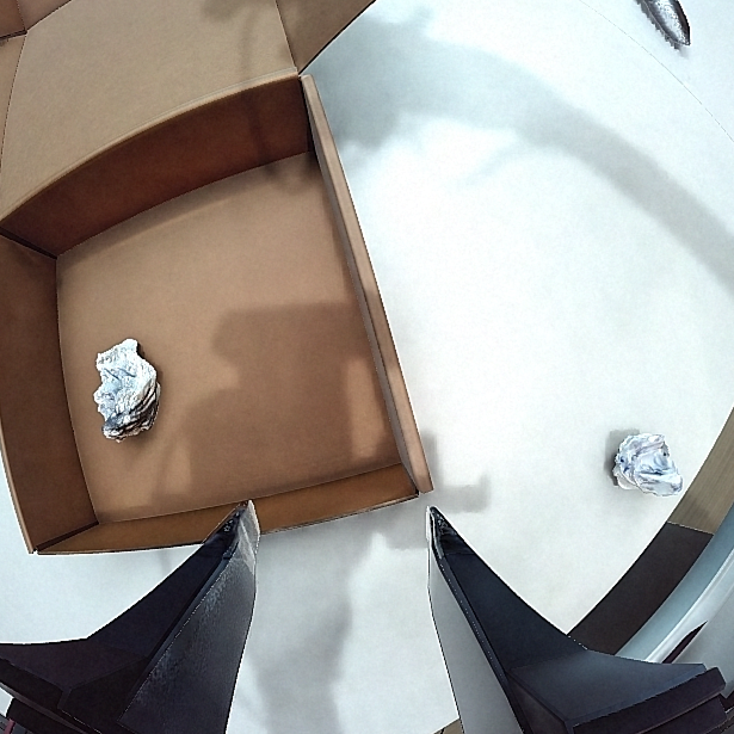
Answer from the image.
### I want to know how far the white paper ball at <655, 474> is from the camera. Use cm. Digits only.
15.9

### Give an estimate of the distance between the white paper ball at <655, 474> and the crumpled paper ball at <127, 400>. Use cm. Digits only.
27.9

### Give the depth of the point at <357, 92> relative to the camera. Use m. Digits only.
0.200

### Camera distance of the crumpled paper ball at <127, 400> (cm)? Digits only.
16.6

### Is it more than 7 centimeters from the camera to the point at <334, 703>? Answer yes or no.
Yes

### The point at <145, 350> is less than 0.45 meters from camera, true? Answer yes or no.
Yes

